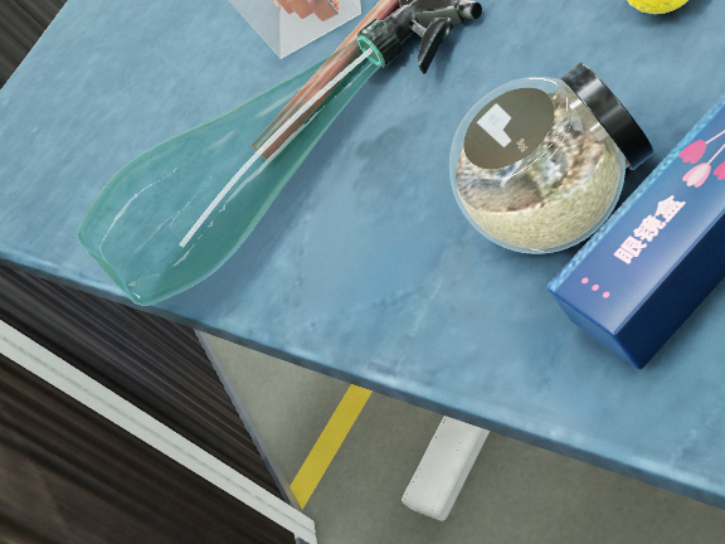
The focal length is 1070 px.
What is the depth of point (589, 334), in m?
0.56
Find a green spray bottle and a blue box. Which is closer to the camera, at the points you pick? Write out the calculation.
Green spray bottle: pixel (232, 175), depth ≈ 71.1 cm
Blue box: pixel (672, 241), depth ≈ 52.0 cm
Compare the depths: 52.0 < 71.1
Answer: blue box
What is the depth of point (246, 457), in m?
1.56
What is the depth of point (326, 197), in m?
0.74
